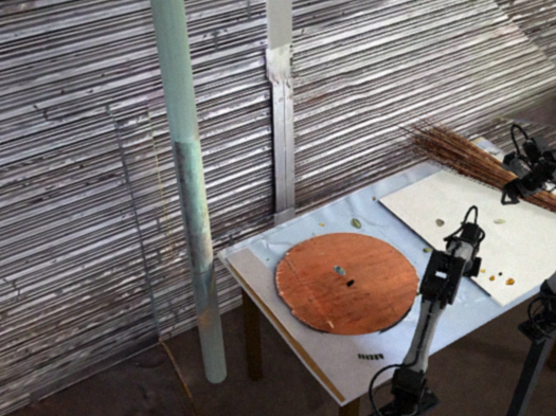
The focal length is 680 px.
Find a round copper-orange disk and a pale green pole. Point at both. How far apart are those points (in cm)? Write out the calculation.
Round copper-orange disk: pixel (299, 279), depth ≈ 229.0 cm
Pale green pole: pixel (172, 17), depth ≈ 179.0 cm
Difference across the image ≈ 81.4 cm
Depth difference = 229.0 − 179.0 = 50.0 cm
Distance = √(difference across the image² + depth difference²) = √(81.4² + 50.0²) = 95.5 cm
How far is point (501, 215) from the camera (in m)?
2.547
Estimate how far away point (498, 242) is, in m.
2.430
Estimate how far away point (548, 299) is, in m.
2.062
